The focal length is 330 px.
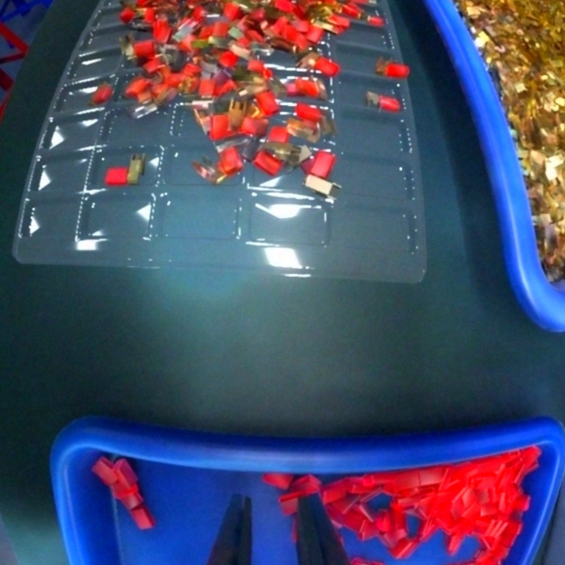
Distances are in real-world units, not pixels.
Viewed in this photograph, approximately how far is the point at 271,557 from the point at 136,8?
1.039 ft

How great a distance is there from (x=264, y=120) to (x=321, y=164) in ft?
0.112

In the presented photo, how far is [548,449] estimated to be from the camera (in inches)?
4.42

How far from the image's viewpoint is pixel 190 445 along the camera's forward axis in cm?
10.0

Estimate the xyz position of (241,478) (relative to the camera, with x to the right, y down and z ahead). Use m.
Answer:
(-0.016, 0.081, 0.119)

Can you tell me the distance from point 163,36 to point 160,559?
10.88 inches

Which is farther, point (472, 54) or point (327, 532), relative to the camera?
point (472, 54)

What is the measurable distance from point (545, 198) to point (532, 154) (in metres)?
0.022

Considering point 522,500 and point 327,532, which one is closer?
point 327,532

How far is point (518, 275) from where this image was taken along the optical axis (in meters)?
0.111

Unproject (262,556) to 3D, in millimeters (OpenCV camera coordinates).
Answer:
(-7, 126, 115)

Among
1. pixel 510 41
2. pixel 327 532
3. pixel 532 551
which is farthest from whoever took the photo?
pixel 510 41

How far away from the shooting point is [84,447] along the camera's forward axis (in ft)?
0.320

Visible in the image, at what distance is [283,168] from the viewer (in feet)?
0.467

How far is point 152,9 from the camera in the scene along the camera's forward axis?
14.3cm

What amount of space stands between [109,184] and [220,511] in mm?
159

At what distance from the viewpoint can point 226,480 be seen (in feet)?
0.390

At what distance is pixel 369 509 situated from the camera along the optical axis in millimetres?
113

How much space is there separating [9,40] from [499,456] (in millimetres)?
1433

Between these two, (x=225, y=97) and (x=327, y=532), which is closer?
(x=327, y=532)

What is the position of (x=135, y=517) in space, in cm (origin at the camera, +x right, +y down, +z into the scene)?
(-6.4, 10.4, 11.0)

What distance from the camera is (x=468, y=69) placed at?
0.122 meters

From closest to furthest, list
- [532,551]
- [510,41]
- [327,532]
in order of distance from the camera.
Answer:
[327,532]
[532,551]
[510,41]
